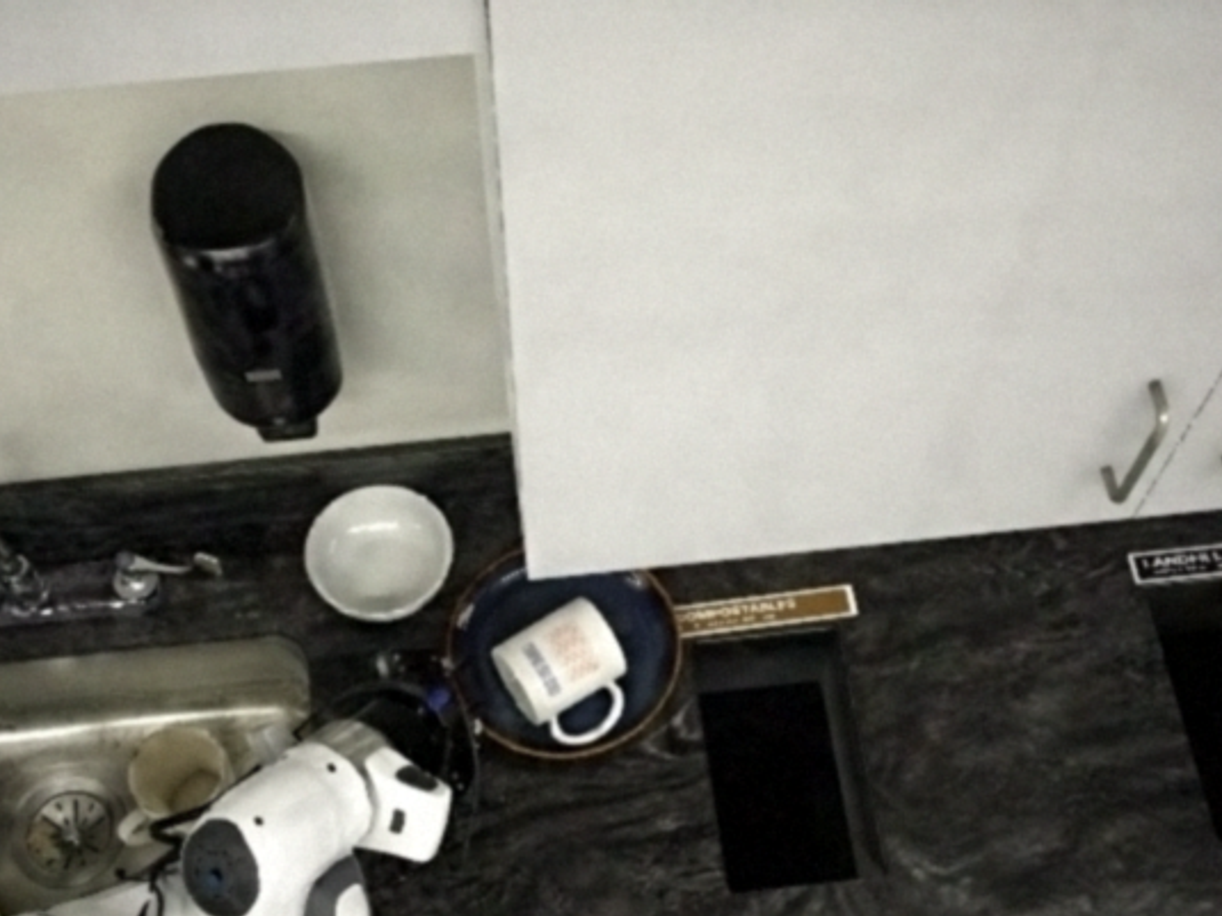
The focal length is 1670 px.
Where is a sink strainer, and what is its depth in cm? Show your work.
Position in the image: (83, 830)
Endpoints: (39, 865), (100, 804)
Size in the image = √((100 - 39)² + (865 - 804)²) = 86 px
Real size ≈ 8.2 cm
Depth = focal length × real size / size in the image = 1670 × 8.2 / 86 = 159.2 cm
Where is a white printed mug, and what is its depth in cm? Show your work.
Position in the image: (579, 668)
Endpoints: (537, 622), (603, 733)
Size in the image = √((603 - 537)² + (733 - 622)²) = 129 px
Real size ≈ 11.9 cm
Depth = focal length × real size / size in the image = 1670 × 11.9 / 129 = 154.1 cm
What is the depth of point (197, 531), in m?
1.655
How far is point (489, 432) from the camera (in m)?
1.586
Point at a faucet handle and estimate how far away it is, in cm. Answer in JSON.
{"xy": [202, 572], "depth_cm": 154.5}
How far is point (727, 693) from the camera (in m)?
2.022
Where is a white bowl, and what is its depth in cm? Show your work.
Position in the image: (368, 572)
Endpoints: (329, 601), (430, 500)
Size in the image = √((430 - 329)² + (601 - 500)²) = 143 px
Real size ≈ 13.7 cm
Depth = focal length × real size / size in the image = 1670 × 13.7 / 143 = 160.0 cm
